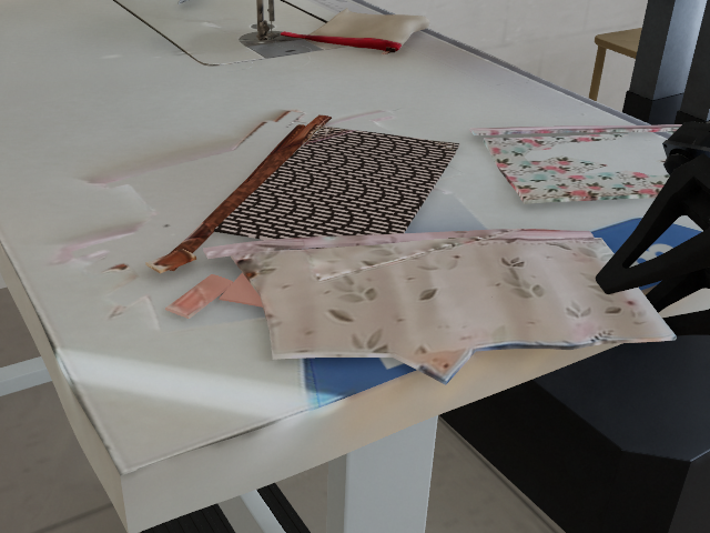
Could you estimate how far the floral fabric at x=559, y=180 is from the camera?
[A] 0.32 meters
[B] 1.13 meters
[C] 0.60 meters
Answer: C
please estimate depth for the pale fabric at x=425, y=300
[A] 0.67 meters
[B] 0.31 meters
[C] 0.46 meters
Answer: C
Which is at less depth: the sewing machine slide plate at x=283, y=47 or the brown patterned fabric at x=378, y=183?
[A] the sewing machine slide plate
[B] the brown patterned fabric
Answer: B
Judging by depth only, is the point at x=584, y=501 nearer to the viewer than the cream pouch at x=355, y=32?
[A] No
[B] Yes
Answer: A
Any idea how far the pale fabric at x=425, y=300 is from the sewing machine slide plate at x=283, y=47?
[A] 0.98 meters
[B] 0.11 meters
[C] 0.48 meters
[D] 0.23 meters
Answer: C
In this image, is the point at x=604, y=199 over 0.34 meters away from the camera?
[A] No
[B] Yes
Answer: B
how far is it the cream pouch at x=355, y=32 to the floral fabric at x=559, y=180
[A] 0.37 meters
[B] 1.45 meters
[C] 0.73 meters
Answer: A
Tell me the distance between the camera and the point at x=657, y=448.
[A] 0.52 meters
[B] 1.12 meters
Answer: B
